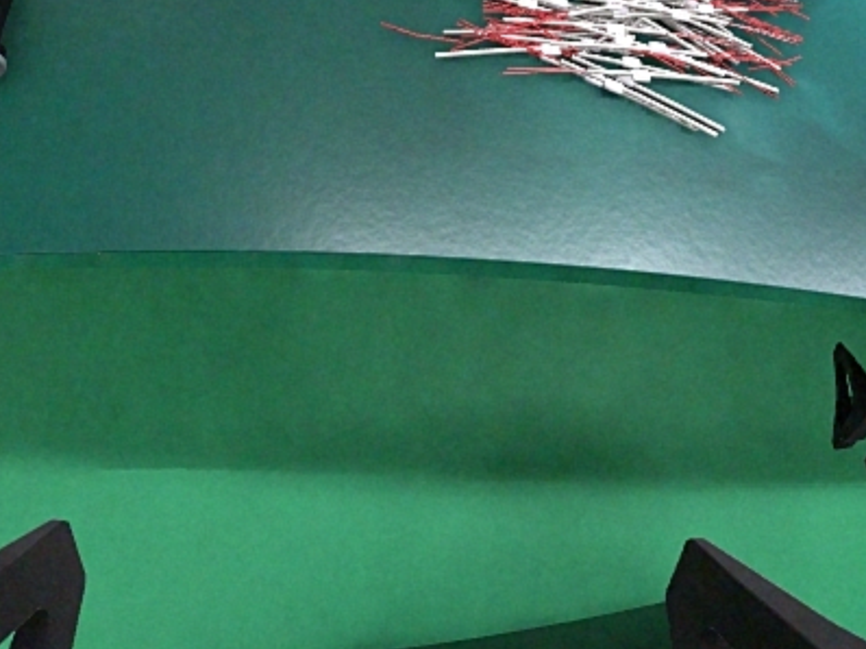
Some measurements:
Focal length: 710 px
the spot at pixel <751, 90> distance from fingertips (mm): 236
